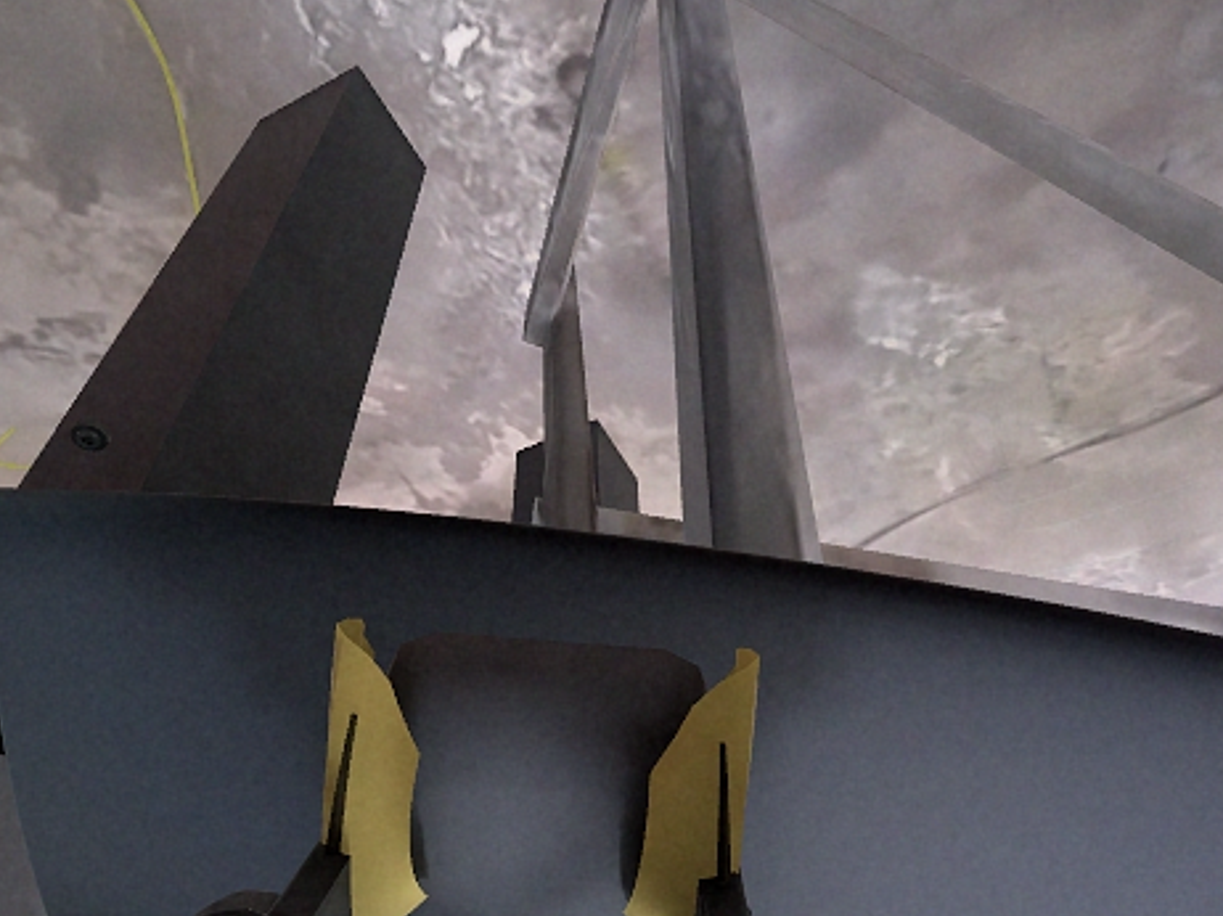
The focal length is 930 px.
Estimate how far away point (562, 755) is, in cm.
13.6
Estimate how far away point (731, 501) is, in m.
0.312
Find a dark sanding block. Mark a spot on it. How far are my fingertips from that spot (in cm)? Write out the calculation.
Where the fingertips would meet: at (537, 860), depth ≈ 15.5 cm
Dark sanding block: at (583, 769), depth ≈ 13.5 cm
Forward = object depth - fingertip depth = 13.5 - 15.5 = -2.0 cm
Right of the fingertips ≈ 0.8 cm
Down from the fingertips ≈ -2.3 cm
Distance = √(forward² + right² + down²) = √((-2.0)² + 0.8² + (-2.3)²) = 3.2 cm
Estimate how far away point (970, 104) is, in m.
0.537
